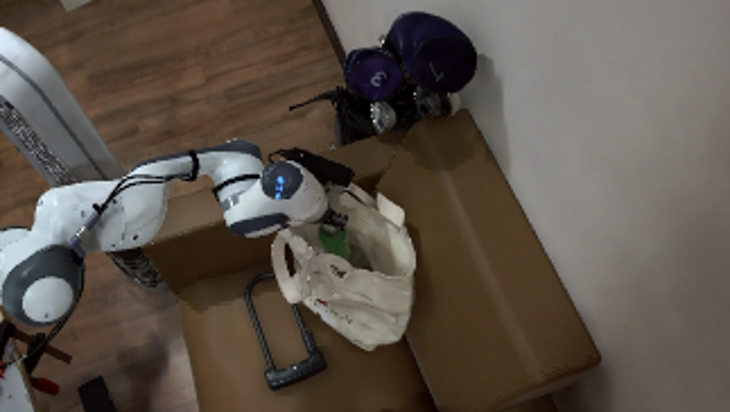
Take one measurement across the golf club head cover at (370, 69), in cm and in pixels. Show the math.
True span ≈ 10.5 cm
Edge pixels: (359, 47), (385, 99)
Apparent span = sqrt((385 - 359)^2 + (99 - 47)^2) = 58 px
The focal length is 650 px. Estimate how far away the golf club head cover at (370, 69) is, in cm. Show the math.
Distance = focal length * true span / apparent span = 650 * 10.5 / 58 = 117.7 cm
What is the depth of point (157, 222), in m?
1.035
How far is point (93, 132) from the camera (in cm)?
147.7
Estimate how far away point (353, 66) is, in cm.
112.4
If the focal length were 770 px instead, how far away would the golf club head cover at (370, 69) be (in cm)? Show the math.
Distance = focal length * true span / apparent span = 770 * 10.5 / 58 = 139.4 cm
